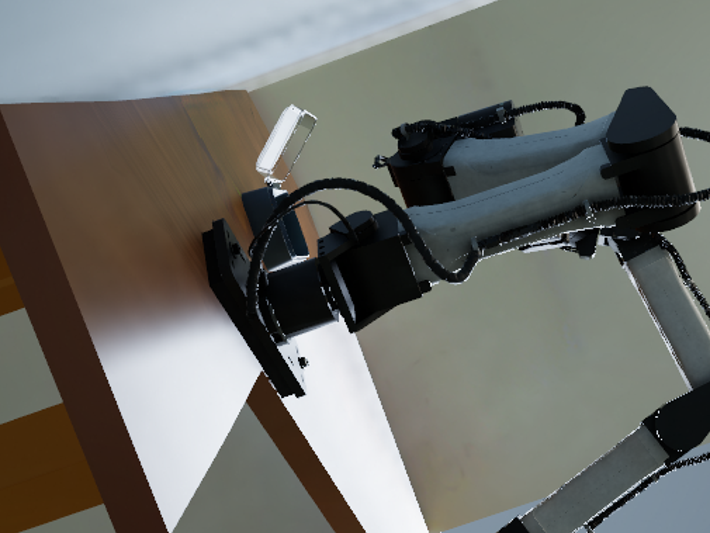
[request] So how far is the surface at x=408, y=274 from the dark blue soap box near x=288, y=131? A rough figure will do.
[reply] 29 cm
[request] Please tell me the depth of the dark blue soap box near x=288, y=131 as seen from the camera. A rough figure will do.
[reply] 140 cm
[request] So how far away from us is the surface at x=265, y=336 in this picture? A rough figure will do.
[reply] 117 cm
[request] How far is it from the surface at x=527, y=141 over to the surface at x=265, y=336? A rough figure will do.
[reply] 32 cm
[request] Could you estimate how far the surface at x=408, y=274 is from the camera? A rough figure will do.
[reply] 118 cm
